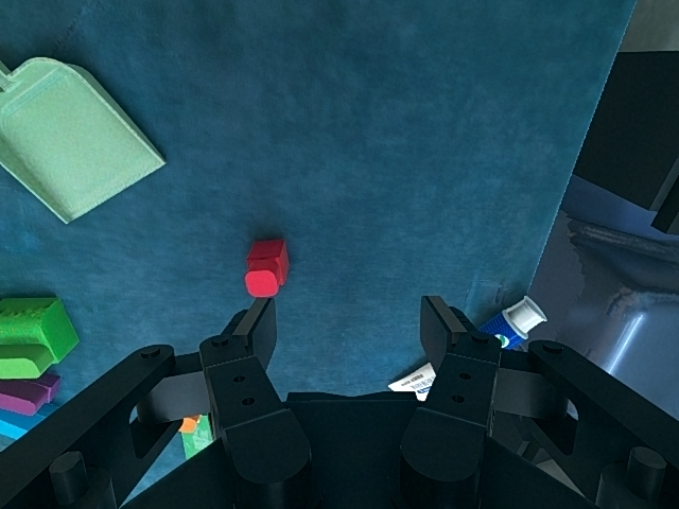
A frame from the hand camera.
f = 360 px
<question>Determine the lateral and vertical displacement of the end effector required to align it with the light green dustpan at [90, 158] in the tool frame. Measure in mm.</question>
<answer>left: 232 mm and up: 69 mm</answer>
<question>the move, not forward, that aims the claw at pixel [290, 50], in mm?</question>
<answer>left: 45 mm and up: 153 mm</answer>
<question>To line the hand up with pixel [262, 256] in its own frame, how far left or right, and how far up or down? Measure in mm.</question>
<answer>left: 77 mm and down: 20 mm</answer>
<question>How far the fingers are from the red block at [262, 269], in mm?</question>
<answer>183 mm</answer>
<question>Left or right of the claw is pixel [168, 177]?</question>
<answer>left</answer>
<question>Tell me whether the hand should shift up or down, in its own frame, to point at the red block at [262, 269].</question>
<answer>down</answer>
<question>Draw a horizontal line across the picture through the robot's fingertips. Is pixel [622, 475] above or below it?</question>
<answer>below</answer>
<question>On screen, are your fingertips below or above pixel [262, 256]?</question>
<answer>below</answer>
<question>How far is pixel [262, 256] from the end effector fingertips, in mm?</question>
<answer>203 mm</answer>
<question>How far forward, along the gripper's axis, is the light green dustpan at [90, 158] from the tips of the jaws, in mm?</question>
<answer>197 mm</answer>
